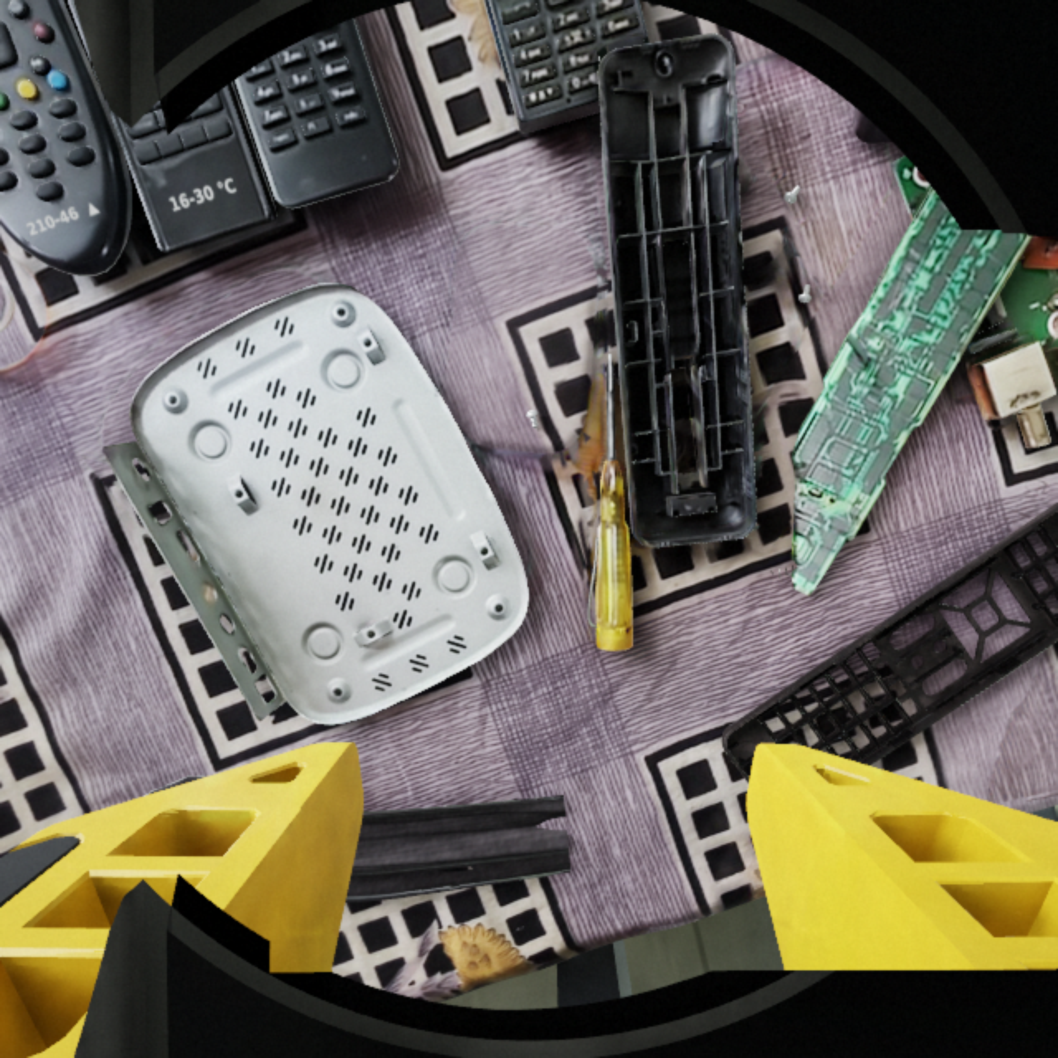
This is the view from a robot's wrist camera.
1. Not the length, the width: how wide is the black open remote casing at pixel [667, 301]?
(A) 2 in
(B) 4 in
(A) 2 in
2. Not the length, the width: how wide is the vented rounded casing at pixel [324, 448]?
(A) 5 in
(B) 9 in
(A) 5 in
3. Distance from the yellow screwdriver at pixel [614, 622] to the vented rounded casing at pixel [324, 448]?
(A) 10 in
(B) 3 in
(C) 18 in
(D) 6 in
(D) 6 in
